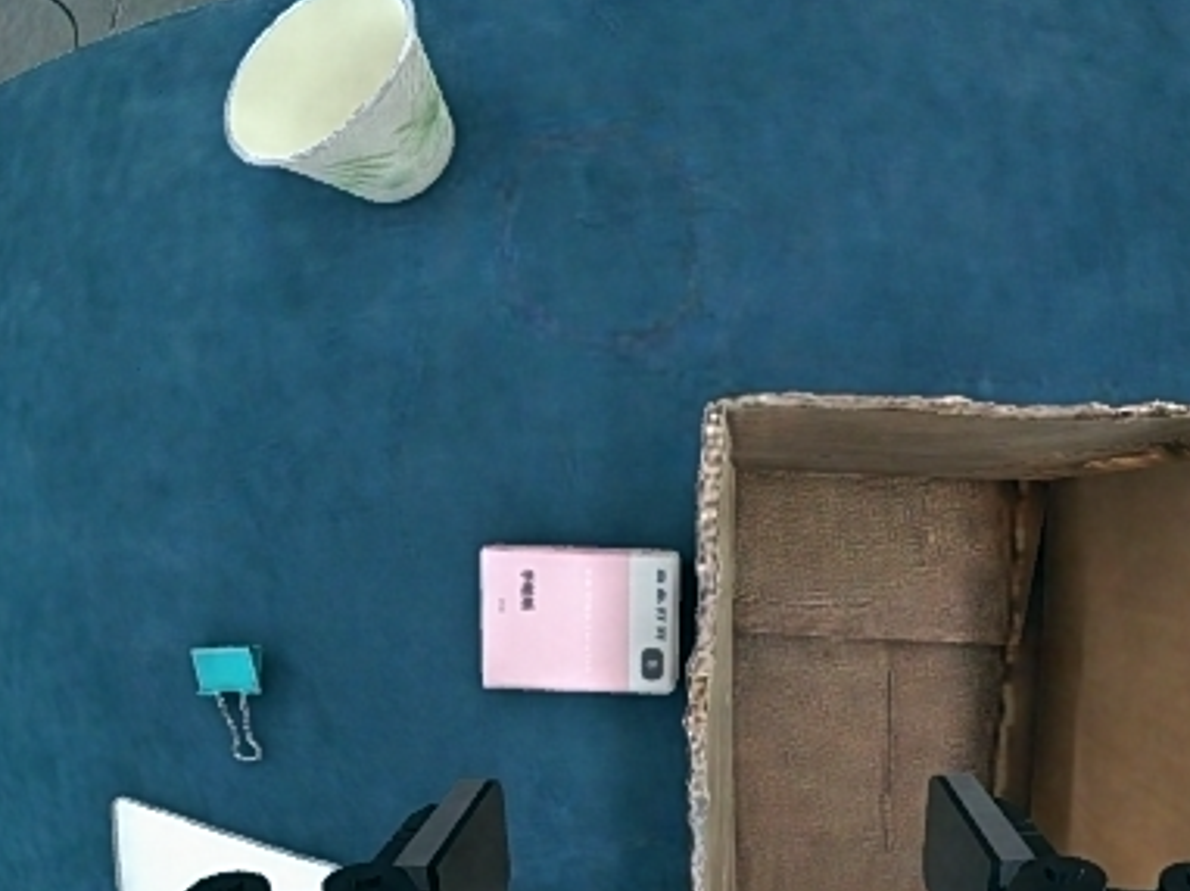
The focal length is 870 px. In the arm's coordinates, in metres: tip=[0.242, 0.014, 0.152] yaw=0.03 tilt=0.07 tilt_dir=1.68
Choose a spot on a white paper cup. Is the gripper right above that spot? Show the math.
White paper cup: at (390, 135)
Spot straight below the gripper: (719, 703)
Gap right in the picture: about -0.113 m
Gap up in the picture: about 0.196 m
Picture right, in the arm's axes = (cos(yaw), sin(yaw)) = (cos(0.03), sin(0.03)) = (1.000, 0.030)
Picture up, in the arm's axes = (-sin(yaw), cos(yaw)) = (-0.030, 1.000)
Move = gap right * picture right + gap up * picture up = -0.113 * (1.000, 0.030) + 0.196 * (-0.030, 1.000) = (-0.119, 0.193) m
Target = tip + move = (0.242, 0.014) + (-0.119, 0.193) = (0.123, 0.207) m
Distance to move = sqrt((-0.119)^2 + 0.193^2) = 0.227 m
Lined up (within 0.02 m)? 0.227 >= 0.02, so no
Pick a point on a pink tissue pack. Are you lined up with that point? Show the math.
Pink tissue pack: at (612, 630)
Spot straight below the gripper: (719, 703)
Gap right in the picture: about -0.040 m
Gap up in the picture: about 0.012 m
Picture right, in the arm's axes = (cos(yaw), sin(yaw)) = (cos(0.03), sin(0.03)) = (1.000, 0.030)
Picture up, in the arm's axes = (-sin(yaw), cos(yaw)) = (-0.030, 1.000)
Move = gap right * picture right + gap up * picture up = -0.040 * (1.000, 0.030) + 0.012 * (-0.030, 1.000) = (-0.040, 0.011) m
Target = tip + move = (0.242, 0.014) + (-0.040, 0.011) = (0.202, 0.025) m
Distance to move = sqrt((-0.040)^2 + 0.011^2) = 0.041 m
Lined up (within 0.02 m)? 0.041 >= 0.02, so no
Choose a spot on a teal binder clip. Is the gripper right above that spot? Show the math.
Teal binder clip: at (222, 671)
Spot straight below the gripper: (719, 703)
Gap right in the picture: about -0.213 m
Gap up in the picture: about -0.006 m (measured parallel to the ground, though from here the point appears above the landing spot)
Picture right, in the arm's axes = (cos(yaw), sin(yaw)) = (cos(0.03), sin(0.03)) = (1.000, 0.030)
Picture up, in the arm's axes = (-sin(yaw), cos(yaw)) = (-0.030, 1.000)
Move = gap right * picture right + gap up * picture up = -0.213 * (1.000, 0.030) + (-0.006) * (-0.030, 1.000) = (-0.213, -0.012) m
Target = tip + move = (0.242, 0.014) + (-0.213, -0.012) = (0.029, 0.002) m
Distance to move = sqrt((-0.213)^2 + (-0.012)^2) = 0.213 m
Lined up (within 0.02 m)? 0.213 >= 0.02, so no
